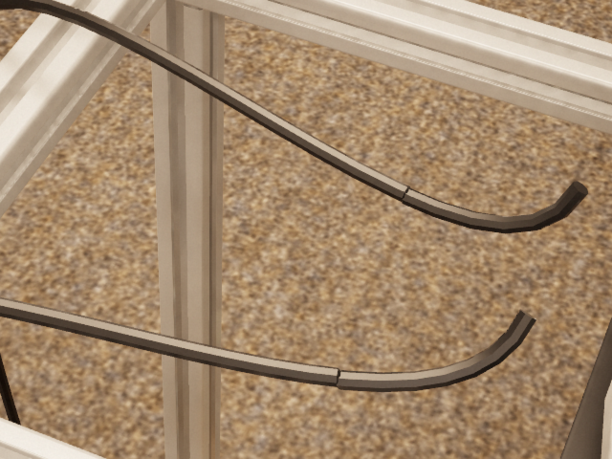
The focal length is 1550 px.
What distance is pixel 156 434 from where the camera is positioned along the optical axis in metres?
0.983

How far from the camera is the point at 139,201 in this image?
1.118 m

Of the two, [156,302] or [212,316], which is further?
[156,302]

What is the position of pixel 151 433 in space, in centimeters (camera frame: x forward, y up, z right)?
(98.3, -12.9, -9.8)

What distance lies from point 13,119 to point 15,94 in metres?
0.017

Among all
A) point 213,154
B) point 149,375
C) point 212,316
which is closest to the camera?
point 213,154

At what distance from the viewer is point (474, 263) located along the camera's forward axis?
1093 millimetres

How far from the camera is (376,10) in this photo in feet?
1.587

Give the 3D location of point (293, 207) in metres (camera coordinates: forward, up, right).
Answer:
(1.120, 0.016, -0.009)

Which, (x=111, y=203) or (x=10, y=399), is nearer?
(x=10, y=399)

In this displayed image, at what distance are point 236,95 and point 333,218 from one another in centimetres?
73.7

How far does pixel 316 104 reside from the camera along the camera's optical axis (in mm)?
1195

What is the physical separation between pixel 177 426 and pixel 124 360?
1.087ft

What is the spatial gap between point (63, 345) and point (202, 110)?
0.512 m

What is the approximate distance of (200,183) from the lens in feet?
1.874

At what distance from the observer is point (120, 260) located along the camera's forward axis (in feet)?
3.540

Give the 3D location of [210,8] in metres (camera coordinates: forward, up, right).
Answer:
(0.508, 0.072, -0.031)

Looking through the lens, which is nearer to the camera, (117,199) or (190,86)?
(190,86)

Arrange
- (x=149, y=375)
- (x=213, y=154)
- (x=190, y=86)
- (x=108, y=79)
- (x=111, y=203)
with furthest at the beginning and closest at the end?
(x=108, y=79), (x=111, y=203), (x=149, y=375), (x=213, y=154), (x=190, y=86)

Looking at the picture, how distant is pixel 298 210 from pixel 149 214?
0.351 feet

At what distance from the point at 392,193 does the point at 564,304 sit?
2.383ft

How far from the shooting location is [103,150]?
1.150 metres

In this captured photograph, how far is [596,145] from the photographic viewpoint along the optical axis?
1179 mm
